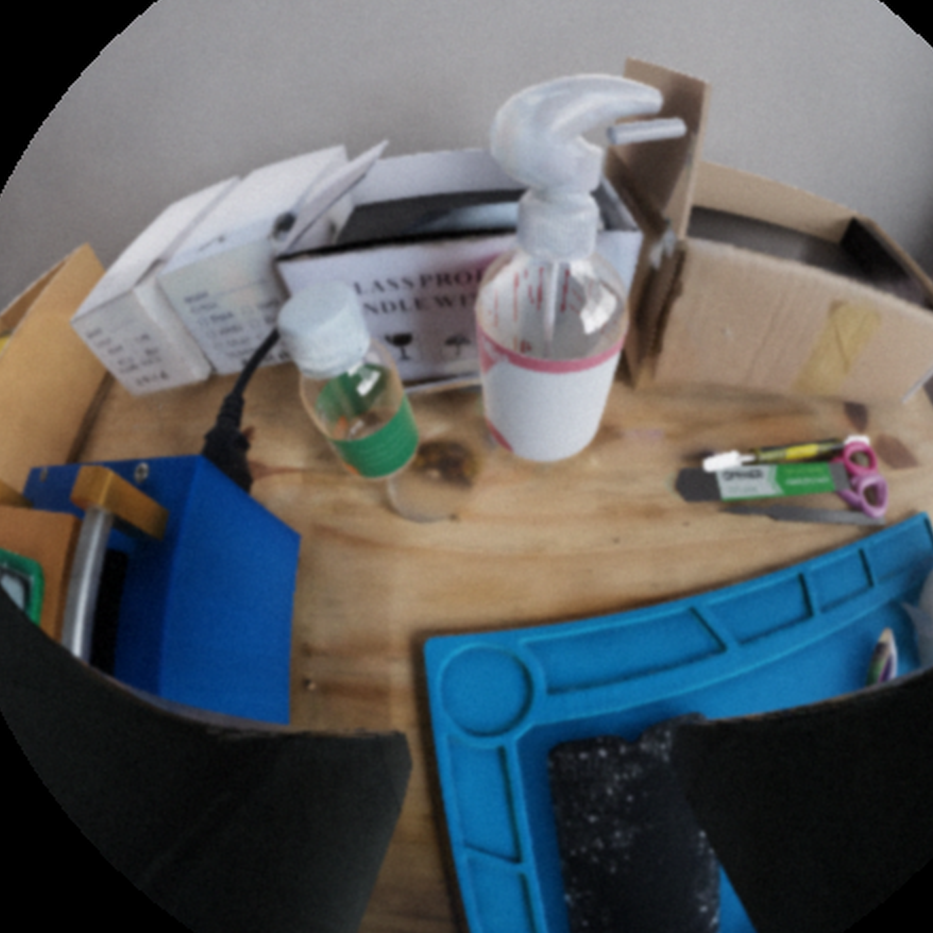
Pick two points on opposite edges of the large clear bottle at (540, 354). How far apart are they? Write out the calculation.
True span ≈ 5.4 cm
Edges: (480, 354), (618, 354)
Span in the image = 618 − 480 = 138 px
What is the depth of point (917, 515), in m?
0.182
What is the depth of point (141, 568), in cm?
8.4
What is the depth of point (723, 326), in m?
0.189
